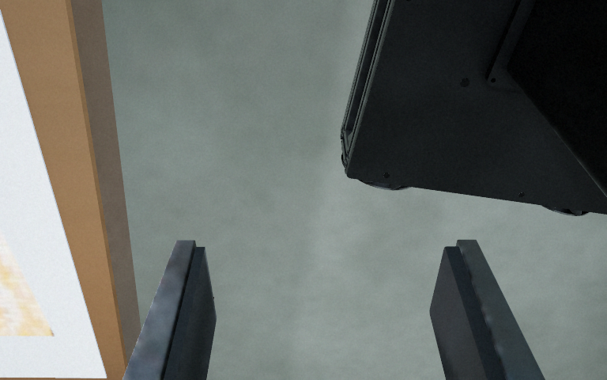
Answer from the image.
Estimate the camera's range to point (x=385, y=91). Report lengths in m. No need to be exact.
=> 0.67
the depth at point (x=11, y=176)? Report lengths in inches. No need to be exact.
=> 6
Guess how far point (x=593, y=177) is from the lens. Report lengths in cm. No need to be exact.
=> 45
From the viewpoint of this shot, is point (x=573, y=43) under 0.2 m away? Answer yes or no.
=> No
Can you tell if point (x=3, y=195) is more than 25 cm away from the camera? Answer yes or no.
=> No
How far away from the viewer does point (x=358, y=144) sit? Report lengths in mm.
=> 725
